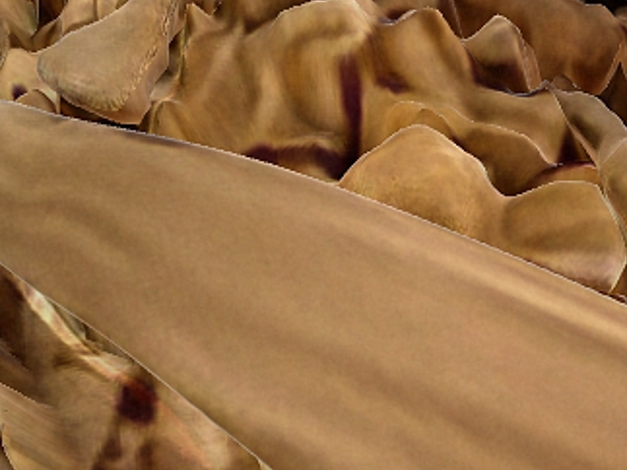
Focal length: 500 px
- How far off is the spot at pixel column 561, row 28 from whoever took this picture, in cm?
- It's 11.1 cm away.
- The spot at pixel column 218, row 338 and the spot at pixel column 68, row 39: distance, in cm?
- That's roughly 6.7 cm.
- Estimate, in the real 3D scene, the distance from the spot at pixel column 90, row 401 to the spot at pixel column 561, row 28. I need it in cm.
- ~13.8 cm
